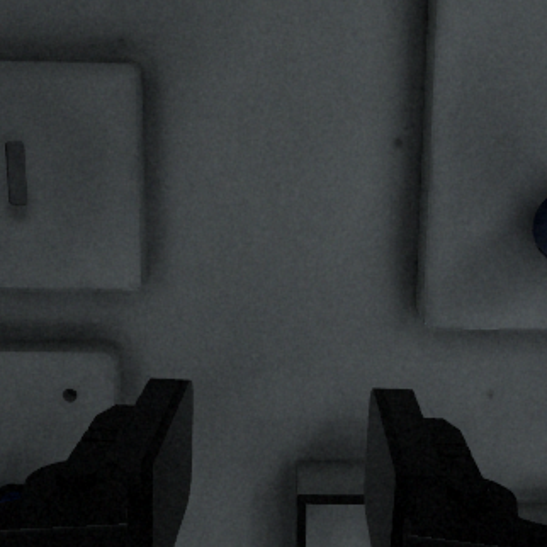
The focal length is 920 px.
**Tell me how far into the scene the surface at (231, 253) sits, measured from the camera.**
220 millimeters

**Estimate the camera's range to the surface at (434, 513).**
106 millimeters

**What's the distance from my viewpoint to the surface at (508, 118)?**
197 millimeters

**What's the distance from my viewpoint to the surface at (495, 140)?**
198 millimeters

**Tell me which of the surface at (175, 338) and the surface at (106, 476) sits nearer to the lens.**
The surface at (106, 476)

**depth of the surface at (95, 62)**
203 millimeters

